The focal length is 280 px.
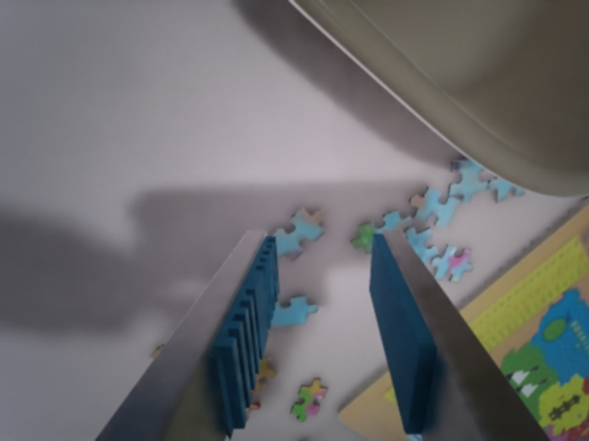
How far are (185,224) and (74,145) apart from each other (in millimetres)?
59

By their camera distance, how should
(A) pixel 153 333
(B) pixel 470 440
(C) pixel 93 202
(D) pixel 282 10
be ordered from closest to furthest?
(B) pixel 470 440 < (D) pixel 282 10 < (C) pixel 93 202 < (A) pixel 153 333

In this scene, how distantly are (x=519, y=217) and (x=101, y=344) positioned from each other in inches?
10.94

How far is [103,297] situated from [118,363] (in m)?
0.046

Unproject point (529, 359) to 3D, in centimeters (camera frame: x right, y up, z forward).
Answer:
(20.2, -11.9, 22.0)

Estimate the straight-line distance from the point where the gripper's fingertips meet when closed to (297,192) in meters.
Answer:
0.074

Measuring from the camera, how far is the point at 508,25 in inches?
5.34

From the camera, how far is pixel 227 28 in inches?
5.18

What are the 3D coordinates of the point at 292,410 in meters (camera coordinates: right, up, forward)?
(0.001, -0.140, 0.208)

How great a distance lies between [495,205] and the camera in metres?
0.175

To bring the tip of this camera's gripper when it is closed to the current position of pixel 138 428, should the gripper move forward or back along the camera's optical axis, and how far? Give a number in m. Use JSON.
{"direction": "back", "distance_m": 0.057}

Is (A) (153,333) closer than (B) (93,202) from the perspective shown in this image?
No

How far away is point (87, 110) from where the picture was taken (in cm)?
13.8

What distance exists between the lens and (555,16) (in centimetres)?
12.3

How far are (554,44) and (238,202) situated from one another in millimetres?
172

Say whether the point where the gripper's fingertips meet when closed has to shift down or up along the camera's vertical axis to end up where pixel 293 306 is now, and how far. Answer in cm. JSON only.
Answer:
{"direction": "down", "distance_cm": 4.1}

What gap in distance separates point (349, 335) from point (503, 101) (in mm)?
167

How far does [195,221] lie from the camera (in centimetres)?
15.9

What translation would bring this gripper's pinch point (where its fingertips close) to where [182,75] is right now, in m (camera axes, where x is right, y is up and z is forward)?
(-0.060, 0.080, 0.045)

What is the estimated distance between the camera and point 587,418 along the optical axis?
0.262 metres

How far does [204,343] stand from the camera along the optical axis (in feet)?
0.153

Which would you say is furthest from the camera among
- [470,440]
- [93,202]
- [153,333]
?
[153,333]

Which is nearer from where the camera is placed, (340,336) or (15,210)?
(15,210)

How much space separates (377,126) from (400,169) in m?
0.029

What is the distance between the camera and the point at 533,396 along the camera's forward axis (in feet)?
0.779

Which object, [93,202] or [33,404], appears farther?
[33,404]

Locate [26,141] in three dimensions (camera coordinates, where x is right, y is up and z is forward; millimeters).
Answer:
(-117, 35, 140)
